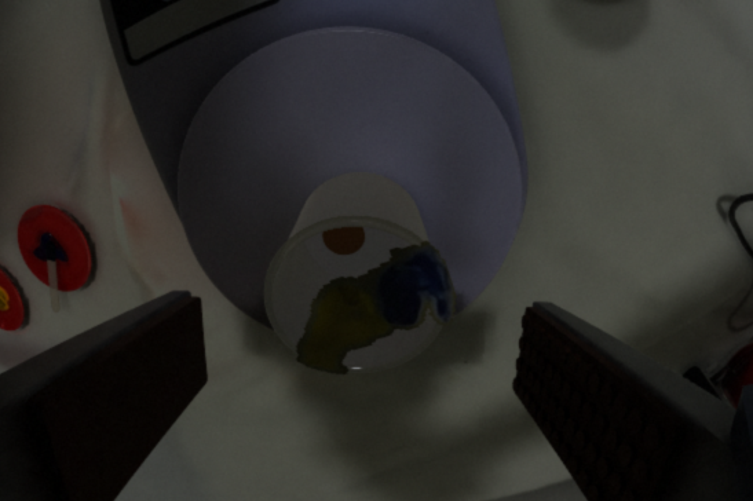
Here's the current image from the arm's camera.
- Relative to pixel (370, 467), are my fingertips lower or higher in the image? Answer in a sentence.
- In the image, the fingertips appear higher than pixel (370, 467).
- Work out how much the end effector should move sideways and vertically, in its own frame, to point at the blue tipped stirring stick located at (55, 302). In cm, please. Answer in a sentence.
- Aligning the claw with the blue tipped stirring stick located at (55, 302) in the tool frame takes 20.0 cm left and 2.4 cm down.
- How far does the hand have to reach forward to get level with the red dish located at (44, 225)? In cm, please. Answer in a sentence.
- Only counting the approach direction, the red dish located at (44, 225) is forward of the fingertip plane by 11.9 cm.
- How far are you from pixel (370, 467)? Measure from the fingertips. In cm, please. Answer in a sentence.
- Measured from the fingertips, pixel (370, 467) is 26.1 cm away.
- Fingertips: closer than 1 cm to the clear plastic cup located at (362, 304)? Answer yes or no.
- No.
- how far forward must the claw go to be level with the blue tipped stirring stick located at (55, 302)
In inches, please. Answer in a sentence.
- In the gripper's forward direction, the gap from the tips to the blue tipped stirring stick located at (55, 302) measures 5.1 in.
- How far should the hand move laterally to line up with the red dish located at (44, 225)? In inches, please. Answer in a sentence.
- To be in line with the red dish located at (44, 225), the fingertips should slide 7.6 in left.
